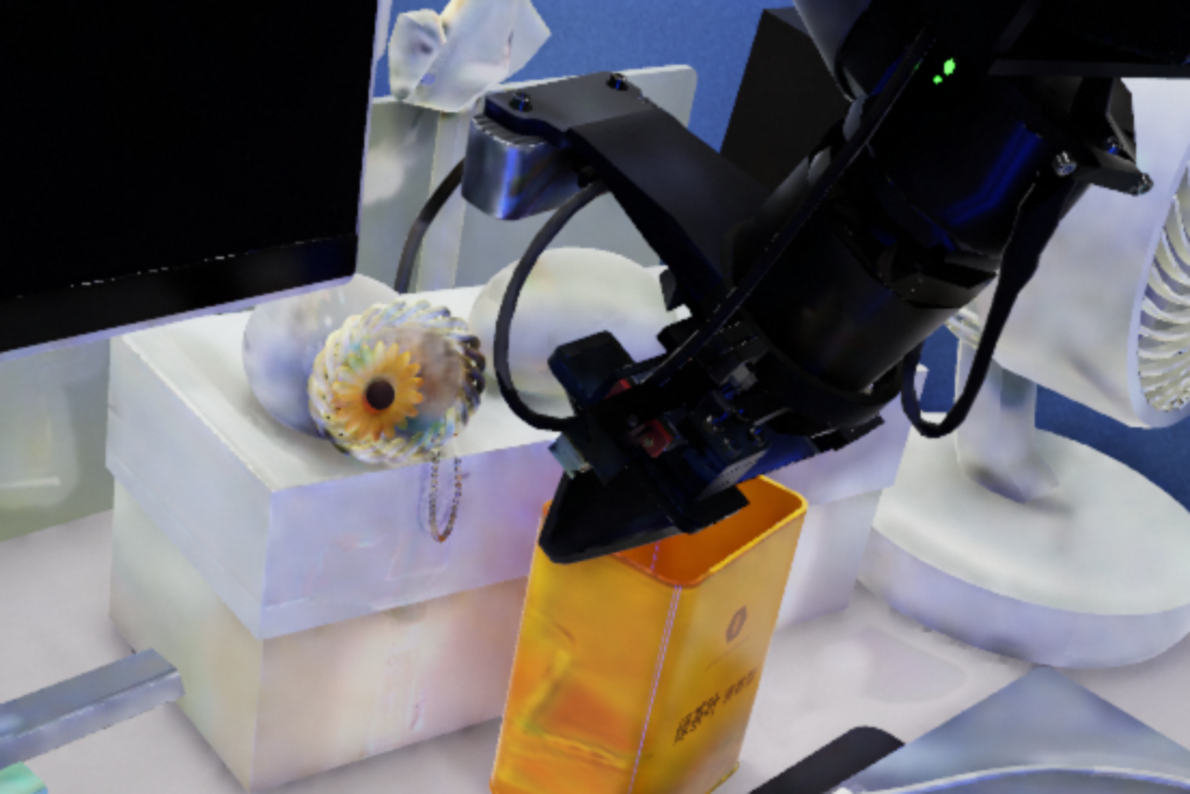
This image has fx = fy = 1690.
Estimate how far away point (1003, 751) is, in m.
0.630
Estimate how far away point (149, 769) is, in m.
0.562
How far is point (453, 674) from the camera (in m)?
0.595
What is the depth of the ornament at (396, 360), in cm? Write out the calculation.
Real size ≈ 5.3 cm
Edges: (334, 444), (438, 306)
Size in the image = √((438 - 334)² + (444 - 306)²) = 173 px
Depth = focal length · real size / size in the image = 1690 · 5.3 / 173 = 51.8 cm
